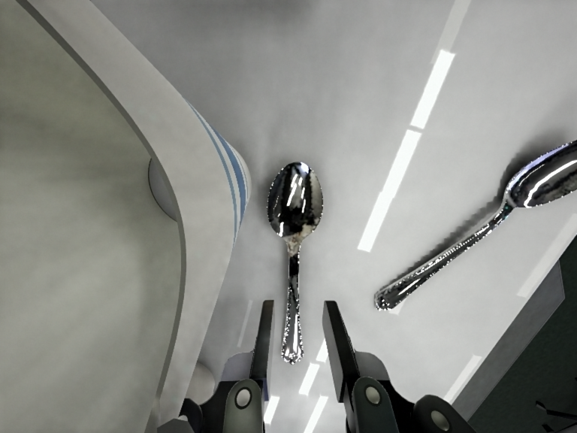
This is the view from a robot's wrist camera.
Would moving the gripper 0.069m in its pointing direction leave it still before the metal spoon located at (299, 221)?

No.

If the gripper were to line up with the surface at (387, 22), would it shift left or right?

Right.

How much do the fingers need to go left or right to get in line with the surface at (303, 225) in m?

Right: 0.004m.

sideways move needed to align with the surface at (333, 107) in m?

Right: 0.021m.

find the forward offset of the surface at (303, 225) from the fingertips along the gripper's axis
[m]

Roughly 0.034m.

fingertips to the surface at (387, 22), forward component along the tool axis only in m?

Roughly 0.052m.

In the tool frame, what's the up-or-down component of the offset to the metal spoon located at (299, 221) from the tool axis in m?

Up: 0.044m.

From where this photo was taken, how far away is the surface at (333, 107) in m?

Roughly 0.106m.

